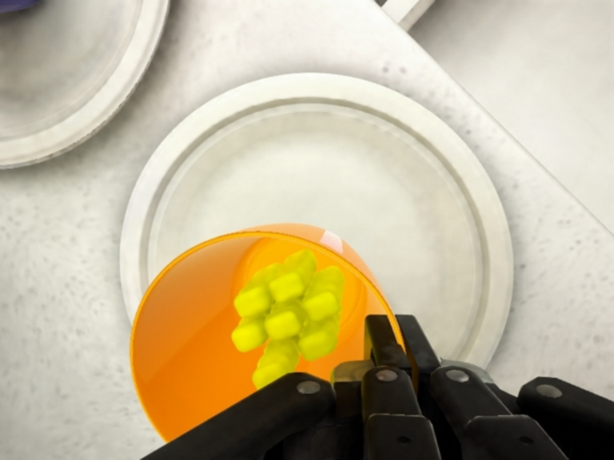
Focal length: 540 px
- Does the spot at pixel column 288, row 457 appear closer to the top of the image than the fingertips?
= no
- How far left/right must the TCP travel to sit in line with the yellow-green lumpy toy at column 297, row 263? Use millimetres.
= 28 left
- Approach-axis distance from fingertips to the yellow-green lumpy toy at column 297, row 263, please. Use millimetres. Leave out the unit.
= 27
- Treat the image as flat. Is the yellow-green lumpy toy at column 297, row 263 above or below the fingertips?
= above
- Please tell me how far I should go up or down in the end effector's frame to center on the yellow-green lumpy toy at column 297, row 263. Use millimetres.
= 18 up
